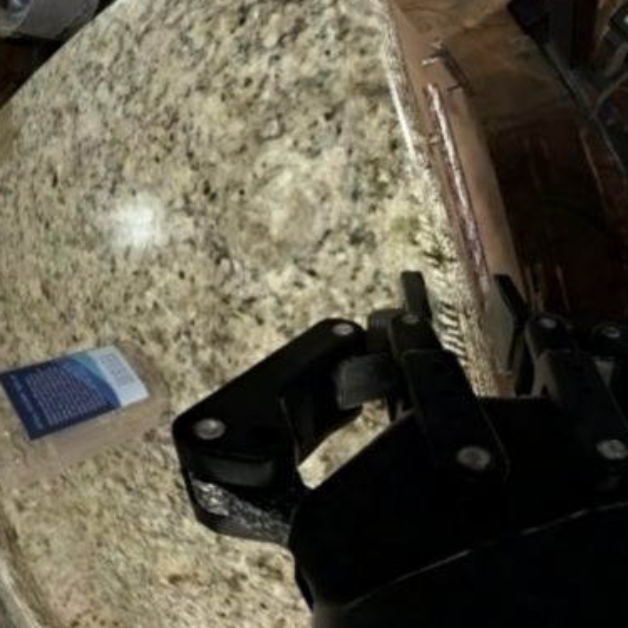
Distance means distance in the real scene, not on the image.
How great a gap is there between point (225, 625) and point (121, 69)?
19.25 inches

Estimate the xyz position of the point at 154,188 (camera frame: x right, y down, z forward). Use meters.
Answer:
(-0.113, -0.083, 0.308)

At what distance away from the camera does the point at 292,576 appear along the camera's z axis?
31.9cm

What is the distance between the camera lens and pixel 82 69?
0.337m

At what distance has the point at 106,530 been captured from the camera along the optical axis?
0.439 m

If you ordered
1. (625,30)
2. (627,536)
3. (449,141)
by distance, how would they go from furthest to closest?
(449,141) > (625,30) > (627,536)

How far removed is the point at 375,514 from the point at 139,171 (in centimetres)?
30.8

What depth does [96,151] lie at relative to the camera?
337 millimetres

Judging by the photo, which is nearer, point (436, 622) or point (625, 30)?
point (436, 622)

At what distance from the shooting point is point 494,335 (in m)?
0.154

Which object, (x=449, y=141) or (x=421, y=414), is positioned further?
(x=449, y=141)

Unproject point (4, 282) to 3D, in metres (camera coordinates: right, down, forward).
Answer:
(-0.350, -0.019, 0.454)

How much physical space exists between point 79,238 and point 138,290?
86 mm

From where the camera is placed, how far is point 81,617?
44.3 cm

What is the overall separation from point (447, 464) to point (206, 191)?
0.832 feet

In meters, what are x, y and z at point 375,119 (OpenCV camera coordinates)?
(0.031, -0.100, 0.225)

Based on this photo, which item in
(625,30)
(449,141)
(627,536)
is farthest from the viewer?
(449,141)

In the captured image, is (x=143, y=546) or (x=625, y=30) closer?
(x=625, y=30)

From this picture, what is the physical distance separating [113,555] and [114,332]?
0.276m

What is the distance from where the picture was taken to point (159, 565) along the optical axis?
403 mm

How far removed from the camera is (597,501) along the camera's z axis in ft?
0.216

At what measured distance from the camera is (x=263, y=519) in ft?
0.265

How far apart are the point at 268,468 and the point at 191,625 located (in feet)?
1.515
